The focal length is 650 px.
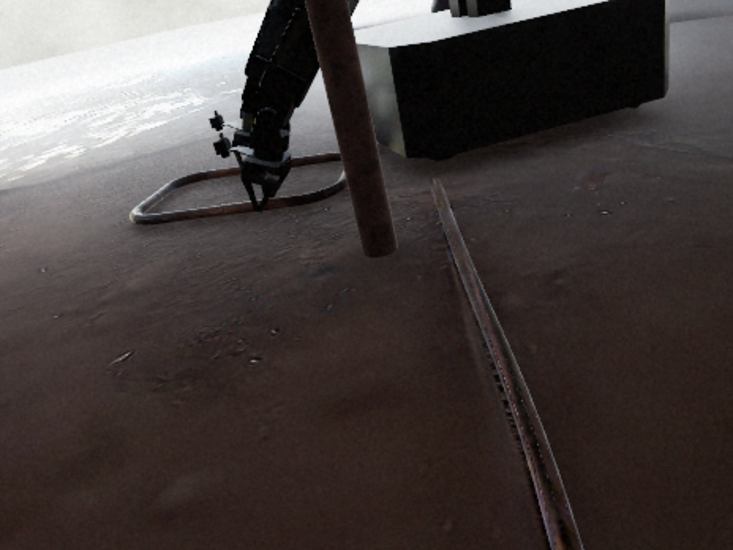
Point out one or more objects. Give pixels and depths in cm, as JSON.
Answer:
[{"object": "long thin bar", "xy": [553, 512], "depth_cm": 45.7}, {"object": "post", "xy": [364, 179], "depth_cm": 92.9}]

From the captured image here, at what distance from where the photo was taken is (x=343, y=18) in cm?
84.2

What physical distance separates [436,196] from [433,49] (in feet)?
0.866

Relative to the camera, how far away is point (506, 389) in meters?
0.606

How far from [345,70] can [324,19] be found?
0.067 meters

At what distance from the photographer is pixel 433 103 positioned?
119.9cm

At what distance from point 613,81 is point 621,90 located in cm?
2.8

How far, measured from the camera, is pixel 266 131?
1.184m

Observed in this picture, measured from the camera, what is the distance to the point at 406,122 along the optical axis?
1.241 m

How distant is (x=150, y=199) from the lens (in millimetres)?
1463

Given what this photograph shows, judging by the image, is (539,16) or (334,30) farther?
(539,16)

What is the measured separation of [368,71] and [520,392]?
94.0cm

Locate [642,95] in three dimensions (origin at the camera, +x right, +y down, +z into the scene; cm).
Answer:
(55.5, -36.1, 130.8)

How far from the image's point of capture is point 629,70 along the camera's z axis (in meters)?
1.280

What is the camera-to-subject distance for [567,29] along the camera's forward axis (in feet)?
3.977

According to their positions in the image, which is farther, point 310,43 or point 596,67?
point 596,67

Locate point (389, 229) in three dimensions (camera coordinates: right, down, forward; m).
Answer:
(0.034, -0.067, 0.973)
